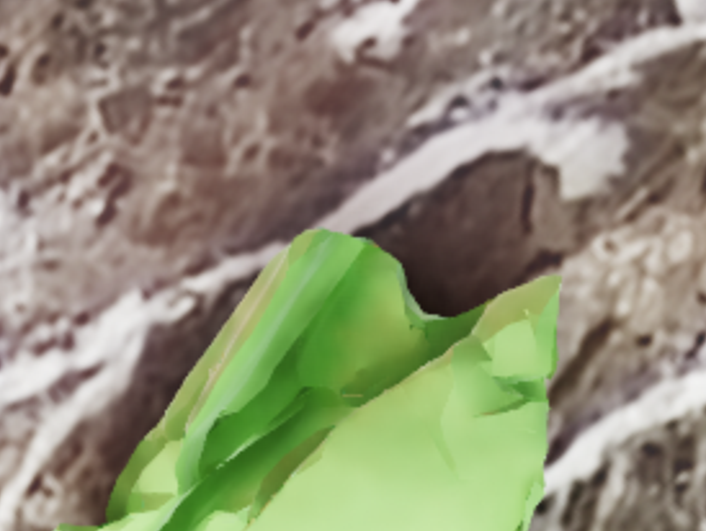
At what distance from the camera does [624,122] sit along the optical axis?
0.581 ft

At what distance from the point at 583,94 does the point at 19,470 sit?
3.41 inches

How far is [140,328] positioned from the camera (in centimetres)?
18.4

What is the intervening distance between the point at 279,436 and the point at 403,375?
0.77 inches

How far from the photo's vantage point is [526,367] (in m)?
0.139

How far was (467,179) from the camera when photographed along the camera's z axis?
0.180 meters

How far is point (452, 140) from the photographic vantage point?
0.181 meters

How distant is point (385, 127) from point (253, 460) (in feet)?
0.157

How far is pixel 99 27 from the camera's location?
0.194 metres

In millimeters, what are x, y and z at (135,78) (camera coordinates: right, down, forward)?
(-29, -25, 191)

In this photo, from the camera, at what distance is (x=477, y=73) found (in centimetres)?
18.2

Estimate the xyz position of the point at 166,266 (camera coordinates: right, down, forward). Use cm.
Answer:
(-2.4, 0.0, 18.5)

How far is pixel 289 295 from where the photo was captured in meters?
0.151

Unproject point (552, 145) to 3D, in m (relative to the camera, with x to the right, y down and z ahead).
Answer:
(0.025, -0.015, 0.178)

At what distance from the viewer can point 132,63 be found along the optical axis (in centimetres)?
19.2

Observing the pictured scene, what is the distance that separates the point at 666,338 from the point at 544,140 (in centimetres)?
3.0
